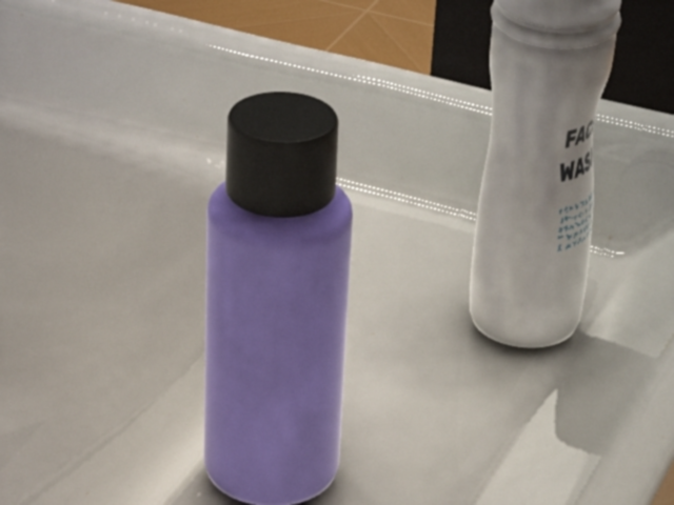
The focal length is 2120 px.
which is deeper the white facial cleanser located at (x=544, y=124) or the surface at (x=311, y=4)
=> The surface at (x=311, y=4).
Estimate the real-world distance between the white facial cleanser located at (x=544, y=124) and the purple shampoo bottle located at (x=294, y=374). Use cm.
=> 12.0 centimetres.
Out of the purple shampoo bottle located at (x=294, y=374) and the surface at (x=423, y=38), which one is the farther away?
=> The surface at (x=423, y=38).
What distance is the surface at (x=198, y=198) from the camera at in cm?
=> 79.1 centimetres.
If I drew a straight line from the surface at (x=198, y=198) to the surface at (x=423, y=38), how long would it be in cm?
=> 180.4 centimetres.
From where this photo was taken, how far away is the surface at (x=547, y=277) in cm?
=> 68.0 centimetres.
